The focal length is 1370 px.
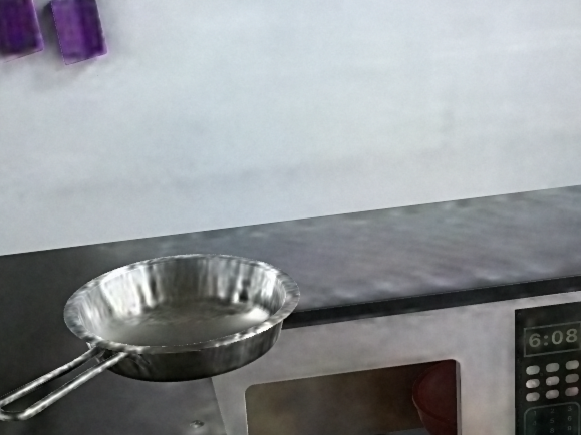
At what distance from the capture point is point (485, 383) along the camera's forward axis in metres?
0.817

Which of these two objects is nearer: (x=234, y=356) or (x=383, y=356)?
(x=234, y=356)

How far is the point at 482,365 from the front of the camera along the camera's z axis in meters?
0.813

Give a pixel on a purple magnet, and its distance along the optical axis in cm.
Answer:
(14, 24), 104.8 cm

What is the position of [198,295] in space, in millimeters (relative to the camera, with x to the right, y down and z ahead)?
(-54, 45, 795)

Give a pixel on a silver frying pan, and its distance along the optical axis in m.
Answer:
[238, 305], 0.786 m

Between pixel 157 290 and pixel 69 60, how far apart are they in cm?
33.2

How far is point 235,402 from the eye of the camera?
0.796 meters

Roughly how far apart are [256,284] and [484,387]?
0.155 m

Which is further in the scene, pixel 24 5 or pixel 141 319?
pixel 24 5

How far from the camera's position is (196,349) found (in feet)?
2.238

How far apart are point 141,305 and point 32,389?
0.139m

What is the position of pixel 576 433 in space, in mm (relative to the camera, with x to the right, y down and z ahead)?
(176, 133, 840)

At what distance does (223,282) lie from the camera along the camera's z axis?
791 mm

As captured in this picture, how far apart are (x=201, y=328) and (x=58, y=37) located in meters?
0.381

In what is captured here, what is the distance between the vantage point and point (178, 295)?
2.609 feet

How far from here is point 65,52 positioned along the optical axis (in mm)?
1062

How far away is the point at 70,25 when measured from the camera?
1055mm
